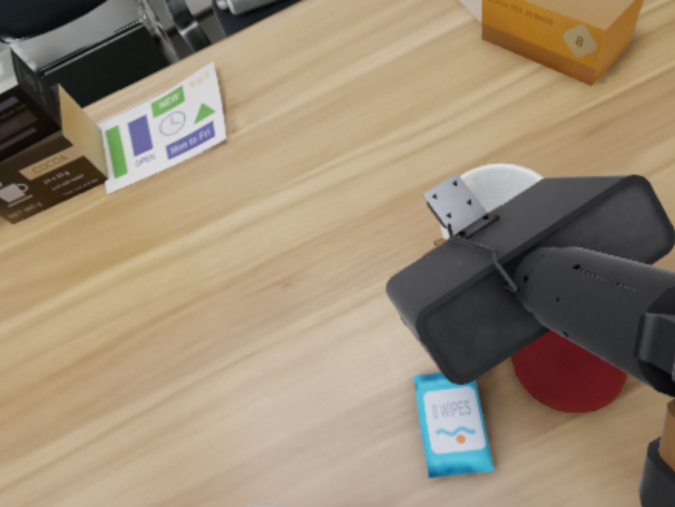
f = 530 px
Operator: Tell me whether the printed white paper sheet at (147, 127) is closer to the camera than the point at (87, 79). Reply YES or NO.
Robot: YES
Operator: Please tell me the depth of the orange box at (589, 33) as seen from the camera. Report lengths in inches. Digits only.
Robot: 21.6
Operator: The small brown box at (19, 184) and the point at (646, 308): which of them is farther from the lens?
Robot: small brown box at (19, 184)
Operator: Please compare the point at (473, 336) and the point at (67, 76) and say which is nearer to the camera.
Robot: point at (473, 336)
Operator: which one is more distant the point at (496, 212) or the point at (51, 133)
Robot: point at (51, 133)
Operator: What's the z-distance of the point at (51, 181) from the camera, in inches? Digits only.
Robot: 26.4
